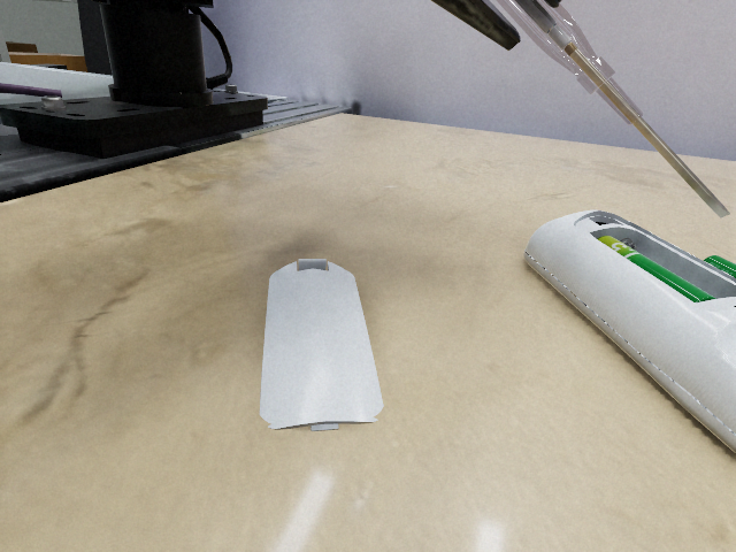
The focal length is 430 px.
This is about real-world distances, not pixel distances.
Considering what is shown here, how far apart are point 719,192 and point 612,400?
11.53 inches

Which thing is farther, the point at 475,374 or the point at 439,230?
the point at 439,230

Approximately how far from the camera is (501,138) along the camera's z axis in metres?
0.451

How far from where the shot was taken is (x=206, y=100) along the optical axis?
0.315 metres

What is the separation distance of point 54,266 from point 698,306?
0.191 metres

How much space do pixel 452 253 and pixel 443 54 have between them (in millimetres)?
432

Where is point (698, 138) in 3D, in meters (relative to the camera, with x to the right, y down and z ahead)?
(0.365, -0.152, 0.472)

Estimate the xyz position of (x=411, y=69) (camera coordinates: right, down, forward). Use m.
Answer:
(0.054, -0.258, 0.534)

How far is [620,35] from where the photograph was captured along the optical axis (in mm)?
455

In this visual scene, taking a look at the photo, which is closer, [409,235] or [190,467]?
[190,467]

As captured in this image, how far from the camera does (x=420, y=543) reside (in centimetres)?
6.9

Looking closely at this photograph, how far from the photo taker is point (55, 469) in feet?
0.250

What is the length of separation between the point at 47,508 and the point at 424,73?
0.558m

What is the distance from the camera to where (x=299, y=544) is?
0.223 feet

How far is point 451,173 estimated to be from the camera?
0.975 ft

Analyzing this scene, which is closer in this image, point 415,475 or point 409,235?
point 415,475

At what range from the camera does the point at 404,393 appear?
10.0cm

